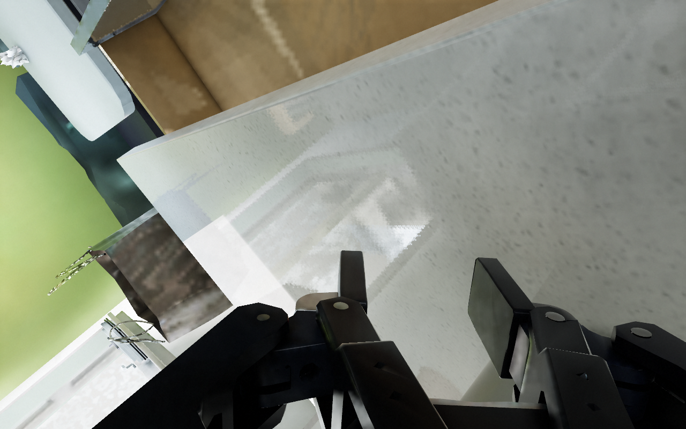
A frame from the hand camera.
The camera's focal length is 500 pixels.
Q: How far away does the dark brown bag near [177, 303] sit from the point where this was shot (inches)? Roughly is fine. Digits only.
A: 40
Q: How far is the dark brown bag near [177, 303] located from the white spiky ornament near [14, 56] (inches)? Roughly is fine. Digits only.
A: 44
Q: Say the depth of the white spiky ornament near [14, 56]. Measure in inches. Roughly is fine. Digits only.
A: 62
